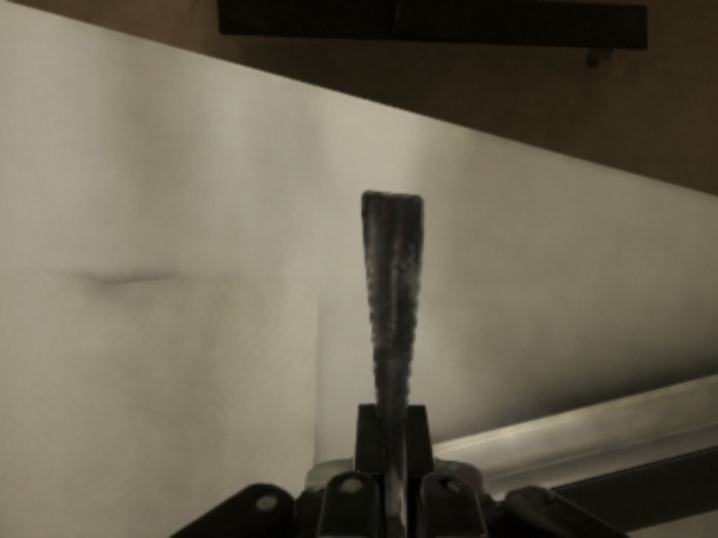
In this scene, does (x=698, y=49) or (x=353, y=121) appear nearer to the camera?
(x=353, y=121)

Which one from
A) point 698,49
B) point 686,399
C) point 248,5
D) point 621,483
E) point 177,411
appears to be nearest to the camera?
point 621,483

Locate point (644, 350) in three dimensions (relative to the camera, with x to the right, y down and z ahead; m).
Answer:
(0.134, 0.038, 0.269)

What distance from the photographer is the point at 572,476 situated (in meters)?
0.276

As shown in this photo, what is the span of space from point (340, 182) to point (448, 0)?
56.8cm

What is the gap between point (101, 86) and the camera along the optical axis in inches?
10.11

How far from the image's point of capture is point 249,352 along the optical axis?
269 mm

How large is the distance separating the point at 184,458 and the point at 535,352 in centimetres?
17.3

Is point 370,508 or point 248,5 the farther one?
point 248,5

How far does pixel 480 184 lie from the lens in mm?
261

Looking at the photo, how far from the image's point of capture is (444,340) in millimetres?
269

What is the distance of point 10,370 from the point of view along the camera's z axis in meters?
0.270

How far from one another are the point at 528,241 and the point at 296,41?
32.27 inches

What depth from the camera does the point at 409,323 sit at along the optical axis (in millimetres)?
155

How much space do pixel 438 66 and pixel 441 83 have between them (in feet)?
0.093

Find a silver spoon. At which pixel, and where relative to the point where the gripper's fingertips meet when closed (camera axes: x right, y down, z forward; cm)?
[395, 316], offset (0.1, -3.7, -1.9)

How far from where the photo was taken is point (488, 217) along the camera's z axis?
0.862 feet

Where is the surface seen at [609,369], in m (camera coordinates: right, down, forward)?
(0.118, 0.047, 0.270)
